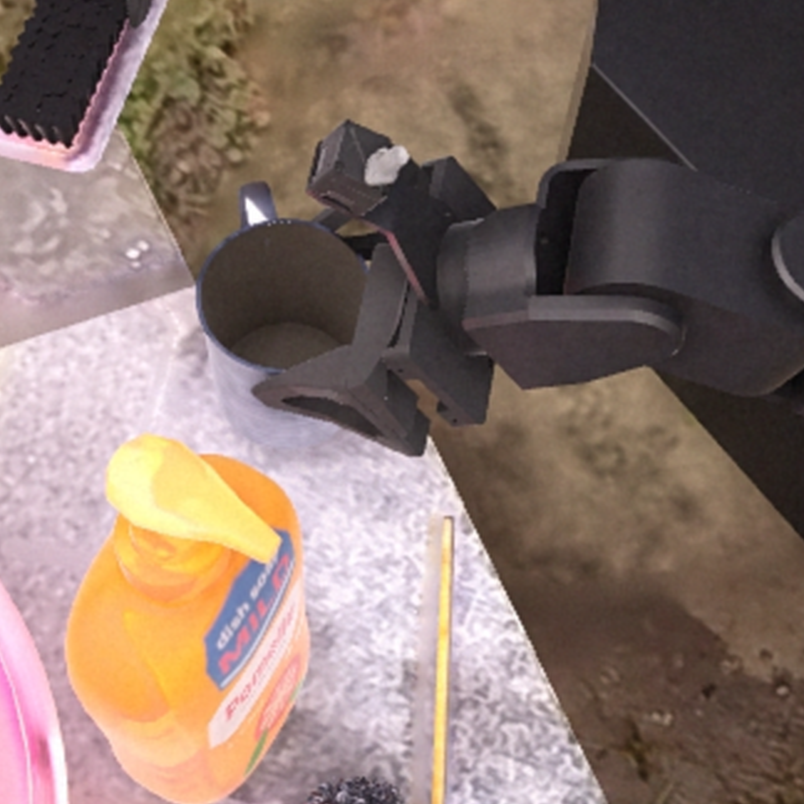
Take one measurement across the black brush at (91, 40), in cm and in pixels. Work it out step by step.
Physical size ≈ 5.4 cm
Endpoints: (35, 17), (141, 62)
Size in the image = √((141 − 35)² + (62 − 17)²) = 115 px
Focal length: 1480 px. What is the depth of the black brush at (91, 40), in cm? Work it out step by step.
Depth = focal length × physical size / size in the image = 1480 × 5.4 / 115 = 69.5 cm
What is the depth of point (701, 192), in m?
0.572
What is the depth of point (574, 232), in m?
0.587
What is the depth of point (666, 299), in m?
0.555
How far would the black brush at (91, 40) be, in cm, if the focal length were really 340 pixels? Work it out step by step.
Depth = focal length × physical size / size in the image = 340 × 5.4 / 115 = 16.0 cm
